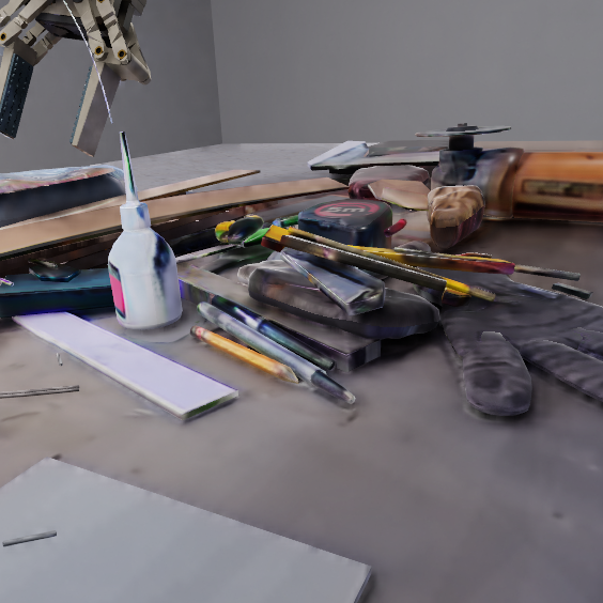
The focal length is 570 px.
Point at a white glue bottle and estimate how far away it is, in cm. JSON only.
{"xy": [160, 304], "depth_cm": 35.7}
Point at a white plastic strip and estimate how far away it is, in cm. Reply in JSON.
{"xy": [198, 389], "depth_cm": 27.8}
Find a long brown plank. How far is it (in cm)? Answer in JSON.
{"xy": [103, 223], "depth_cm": 47.9}
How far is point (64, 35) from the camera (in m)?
0.415
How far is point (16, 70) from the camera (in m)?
0.410
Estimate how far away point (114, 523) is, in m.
0.193
